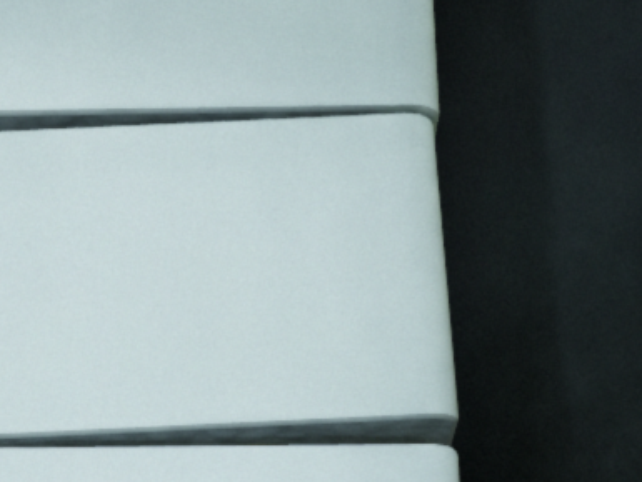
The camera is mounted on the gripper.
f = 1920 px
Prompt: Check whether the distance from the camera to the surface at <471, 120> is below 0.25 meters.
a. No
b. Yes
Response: b

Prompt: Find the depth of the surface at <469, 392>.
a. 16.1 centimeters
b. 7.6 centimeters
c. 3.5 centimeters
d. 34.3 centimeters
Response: a

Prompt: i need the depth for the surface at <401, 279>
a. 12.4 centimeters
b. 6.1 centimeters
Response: a

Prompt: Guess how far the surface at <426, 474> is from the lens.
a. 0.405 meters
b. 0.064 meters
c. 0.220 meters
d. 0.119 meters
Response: d

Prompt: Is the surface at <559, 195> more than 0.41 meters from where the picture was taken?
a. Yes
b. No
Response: b

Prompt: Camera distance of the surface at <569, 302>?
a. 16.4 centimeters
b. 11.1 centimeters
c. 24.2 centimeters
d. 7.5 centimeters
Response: a

